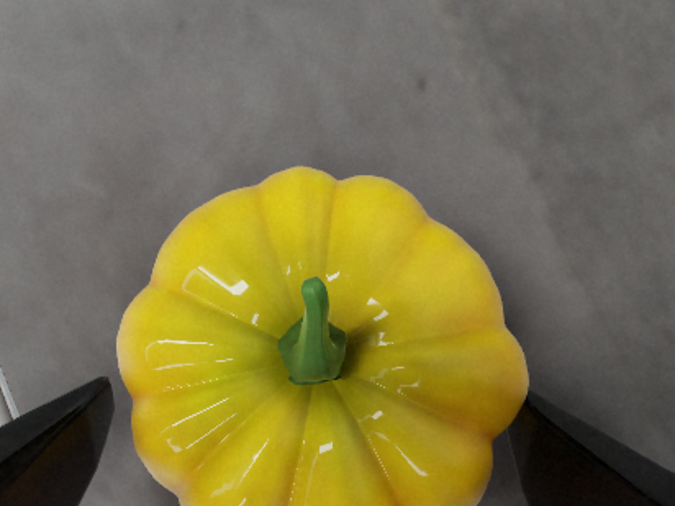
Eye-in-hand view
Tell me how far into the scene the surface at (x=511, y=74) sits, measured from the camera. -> Its depth is about 17.4cm.
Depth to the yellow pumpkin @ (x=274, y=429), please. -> Roughly 8.7cm.
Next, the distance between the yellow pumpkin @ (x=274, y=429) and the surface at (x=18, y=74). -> Estimated: 13.8cm.
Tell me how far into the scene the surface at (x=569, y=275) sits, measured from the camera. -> Around 15.7cm.
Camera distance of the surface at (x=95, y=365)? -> The camera is 14.1cm from the surface at (x=95, y=365).
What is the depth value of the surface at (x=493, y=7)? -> It's 18.0cm away.
